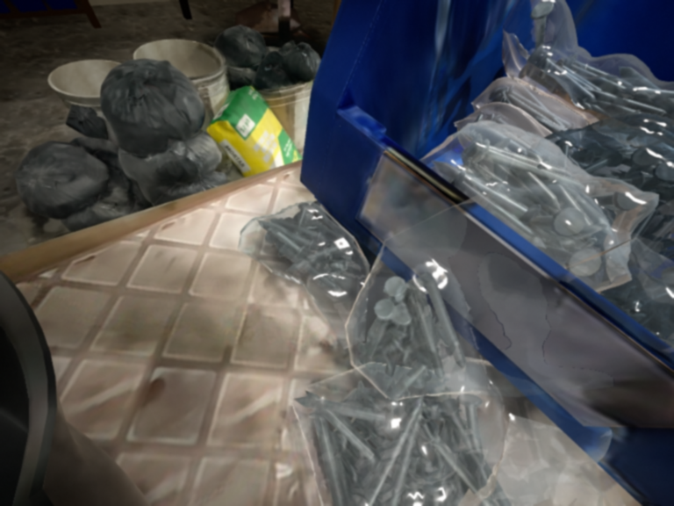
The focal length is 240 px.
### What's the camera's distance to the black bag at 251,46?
1.150m

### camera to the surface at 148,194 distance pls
0.955m

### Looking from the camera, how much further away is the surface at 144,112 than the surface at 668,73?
0.631m

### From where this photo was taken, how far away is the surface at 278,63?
1.182m

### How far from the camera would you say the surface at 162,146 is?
0.888m

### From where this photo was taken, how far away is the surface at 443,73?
0.100m

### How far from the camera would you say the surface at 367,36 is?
0.062m

